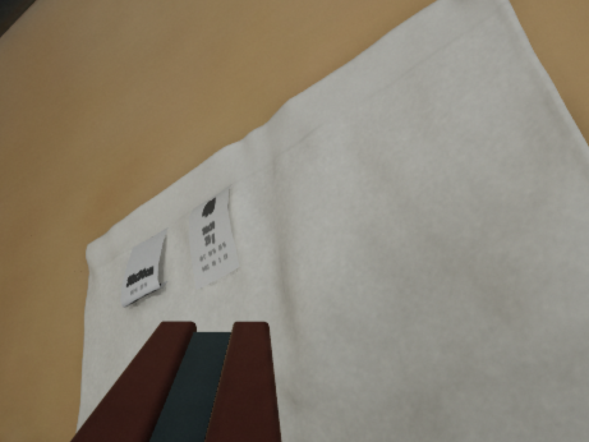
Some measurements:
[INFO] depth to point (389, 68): 0.261 m
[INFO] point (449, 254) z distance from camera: 0.212 m
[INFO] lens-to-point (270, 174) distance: 0.295 m
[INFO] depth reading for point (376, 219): 0.240 m
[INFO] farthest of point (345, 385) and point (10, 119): point (10, 119)
